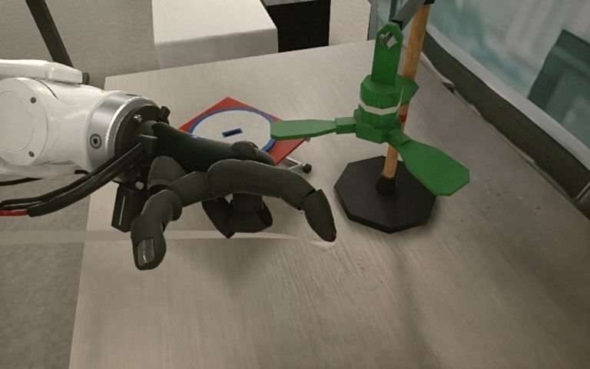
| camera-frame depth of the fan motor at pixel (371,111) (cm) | 36 |
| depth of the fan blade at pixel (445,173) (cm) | 34 |
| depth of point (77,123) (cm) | 33 |
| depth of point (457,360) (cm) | 43 |
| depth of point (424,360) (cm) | 43 |
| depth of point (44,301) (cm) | 132 |
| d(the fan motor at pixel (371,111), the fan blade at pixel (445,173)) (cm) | 9 |
